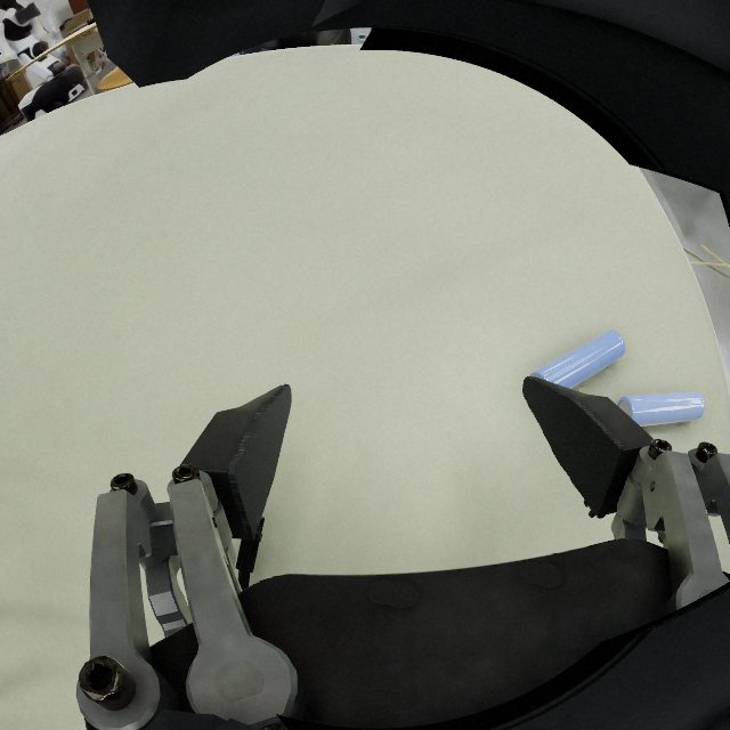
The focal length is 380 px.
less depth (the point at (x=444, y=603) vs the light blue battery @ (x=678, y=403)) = The point at (x=444, y=603)
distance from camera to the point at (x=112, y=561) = 1.4 inches
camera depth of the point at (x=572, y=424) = 3.6 inches
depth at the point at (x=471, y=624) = 1.4 inches
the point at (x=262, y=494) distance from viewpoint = 3.4 inches
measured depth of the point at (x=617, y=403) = 7.0 inches
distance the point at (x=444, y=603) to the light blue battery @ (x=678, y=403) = 8.2 inches
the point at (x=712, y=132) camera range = 0.4 inches
